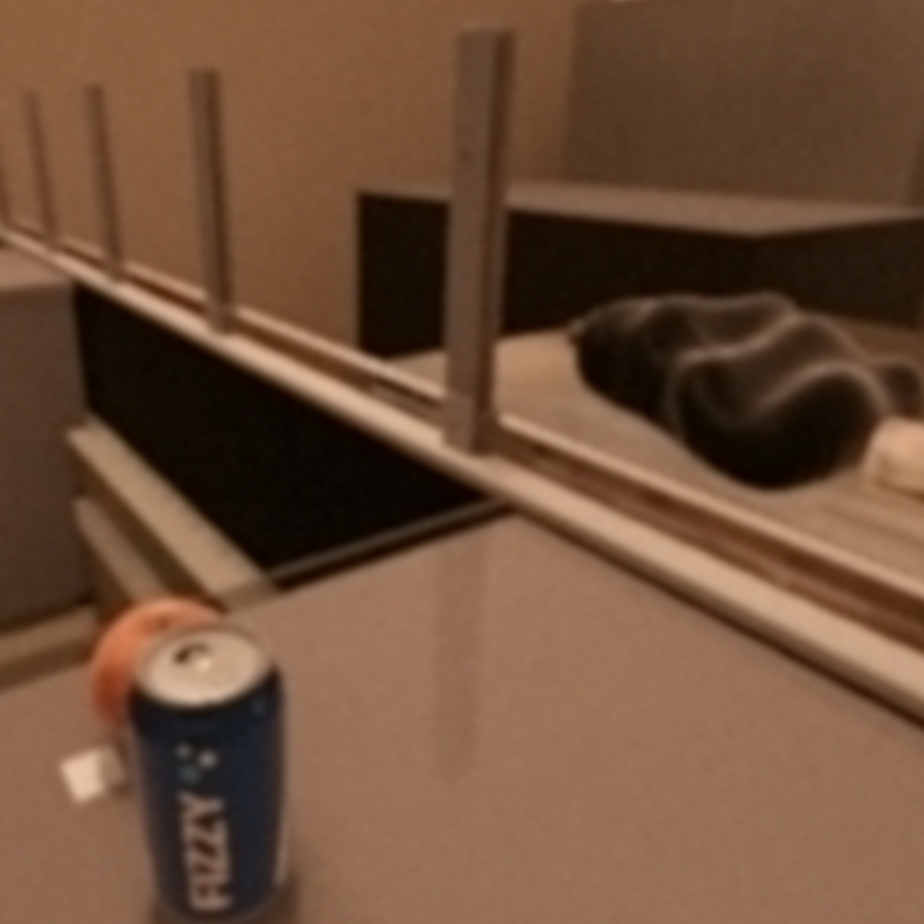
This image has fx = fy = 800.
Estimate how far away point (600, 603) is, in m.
0.585
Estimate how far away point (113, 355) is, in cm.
176.5
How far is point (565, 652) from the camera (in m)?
0.530
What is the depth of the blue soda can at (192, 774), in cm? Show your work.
Real span ≈ 6.2 cm
Endpoints: (133, 779), (289, 767)
Apparent span = √((289 - 133)² + (779 - 767)²) = 156 px
Distance = focal length · real span / apparent span = 800 · 6.2 / 156 = 31.8 cm
